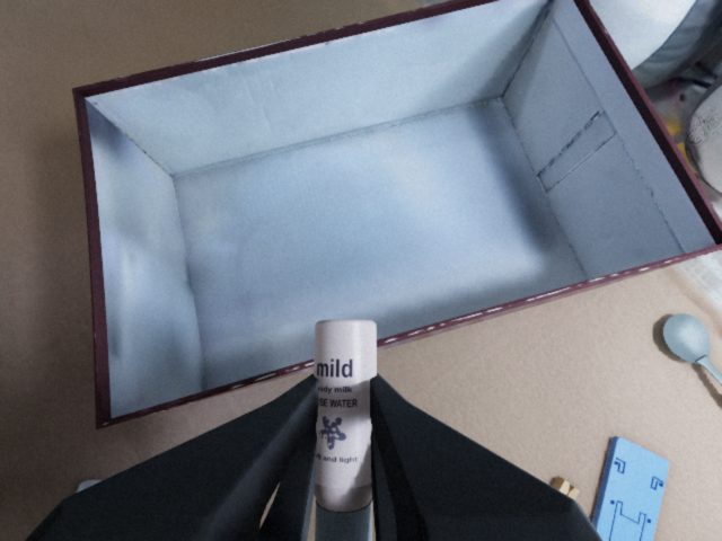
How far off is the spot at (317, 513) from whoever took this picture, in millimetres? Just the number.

94

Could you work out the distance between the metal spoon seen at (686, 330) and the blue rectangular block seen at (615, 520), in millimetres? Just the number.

149

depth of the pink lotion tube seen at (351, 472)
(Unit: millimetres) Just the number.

91

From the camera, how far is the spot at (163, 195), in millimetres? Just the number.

261

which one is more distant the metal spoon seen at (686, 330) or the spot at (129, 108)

metal spoon seen at (686, 330)

